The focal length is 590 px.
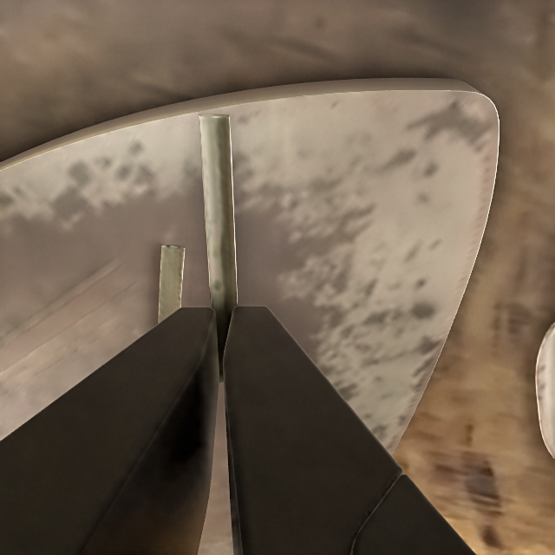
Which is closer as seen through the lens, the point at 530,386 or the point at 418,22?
the point at 418,22

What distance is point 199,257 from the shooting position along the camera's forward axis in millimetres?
89

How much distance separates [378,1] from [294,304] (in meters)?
0.046

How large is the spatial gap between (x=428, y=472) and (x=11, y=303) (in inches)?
3.47

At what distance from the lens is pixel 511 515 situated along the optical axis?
130 mm

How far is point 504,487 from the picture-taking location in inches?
4.96

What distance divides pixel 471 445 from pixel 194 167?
0.265 feet

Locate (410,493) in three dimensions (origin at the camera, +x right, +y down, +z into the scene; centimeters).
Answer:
(0.8, 1.3, 3.5)

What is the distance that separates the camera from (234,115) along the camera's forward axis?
0.079 m

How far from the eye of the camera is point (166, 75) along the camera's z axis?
0.283ft

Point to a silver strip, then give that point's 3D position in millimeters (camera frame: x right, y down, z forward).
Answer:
(218, 160), at (-6, -12, 60)

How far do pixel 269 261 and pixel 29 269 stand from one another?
1.45 inches

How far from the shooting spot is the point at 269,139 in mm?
80

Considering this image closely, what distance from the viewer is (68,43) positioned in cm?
8.4

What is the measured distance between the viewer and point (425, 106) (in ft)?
0.257

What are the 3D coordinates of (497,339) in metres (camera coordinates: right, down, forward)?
(0.040, 0.011, 0.108)
